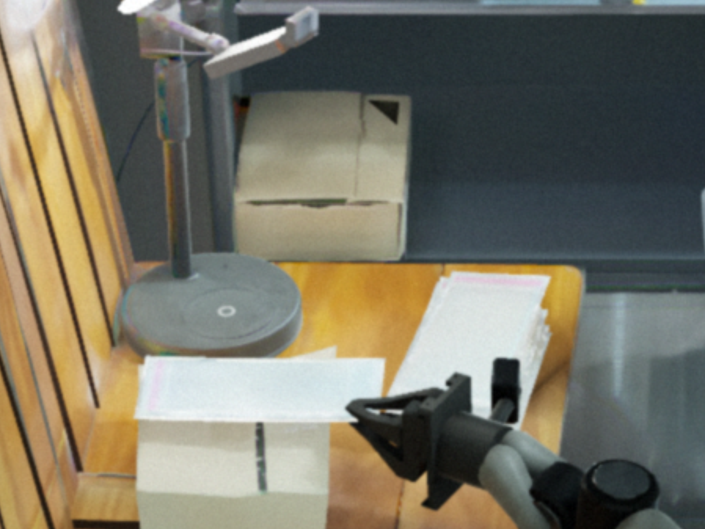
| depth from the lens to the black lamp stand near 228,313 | 3.64 m |
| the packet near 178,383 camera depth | 3.41 m |
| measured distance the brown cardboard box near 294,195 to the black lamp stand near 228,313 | 0.18 m |
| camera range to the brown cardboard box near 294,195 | 3.77 m |
